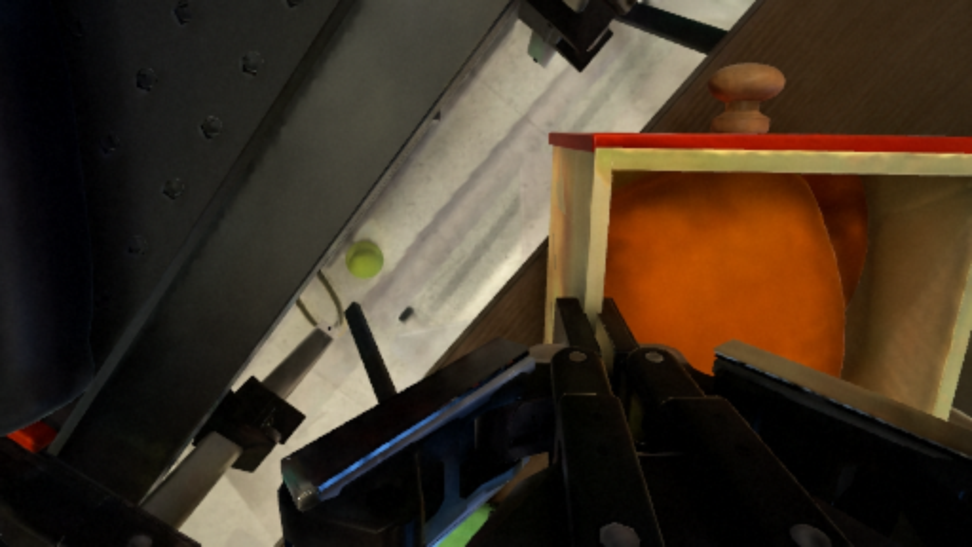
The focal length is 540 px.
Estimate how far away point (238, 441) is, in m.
0.272
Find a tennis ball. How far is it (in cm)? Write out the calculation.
Pixel: (357, 261)
Edge pixels: (345, 260), (383, 260)
Apparent size = 383 - 345 = 38 px
True size ≈ 6.2 cm
Depth = focal length × true size / apparent size = 540 × 6.2 / 38 = 88.1 cm
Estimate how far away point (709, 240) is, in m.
0.177
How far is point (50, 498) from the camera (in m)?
0.196
